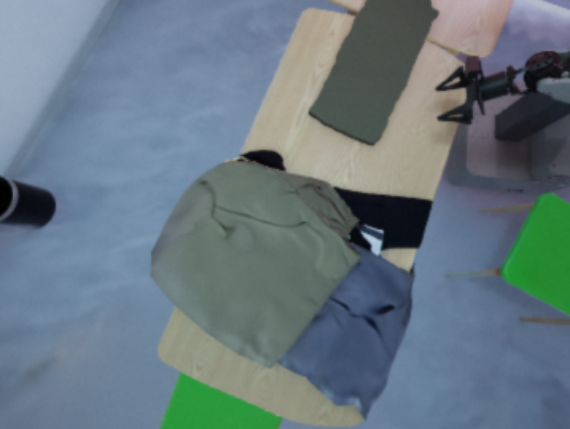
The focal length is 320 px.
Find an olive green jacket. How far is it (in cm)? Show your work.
Position in the image: (288, 227)
Edges: (194, 322), (311, 177)
Apparent size = sqrt((311 - 194)^2 + (322 - 177)^2) = 186 px
True size ≈ 49.6 cm
Distance from the camera = focal length * true size / apparent size = 320 * 49.6 / 186 = 85.3 cm
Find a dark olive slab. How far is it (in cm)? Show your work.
Position in the image: (376, 45)
Edges: (342, 42), (409, 76)
Apparent size = sqrt((409 - 342)^2 + (76 - 42)^2) = 75 px
True size ≈ 24.2 cm
Distance from the camera = focal length * true size / apparent size = 320 * 24.2 / 75 = 103.3 cm
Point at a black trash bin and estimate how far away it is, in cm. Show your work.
Position in the image: (16, 201)
Edges: (6, 226), (15, 180)
Apparent size = sqrt((15 - 6)^2 + (226 - 180)^2) = 47 px
True size ≈ 22.1 cm
Distance from the camera = focal length * true size / apparent size = 320 * 22.1 / 47 = 150.5 cm
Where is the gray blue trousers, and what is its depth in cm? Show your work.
Position in the image: (379, 305)
Edges: (320, 392), (397, 266)
Apparent size = sqrt((397 - 320)^2 + (392 - 266)^2) = 148 px
True size ≈ 38.7 cm
Distance from the camera = focal length * true size / apparent size = 320 * 38.7 / 148 = 83.7 cm
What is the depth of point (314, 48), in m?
1.045
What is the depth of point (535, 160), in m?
1.410
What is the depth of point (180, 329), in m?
0.894
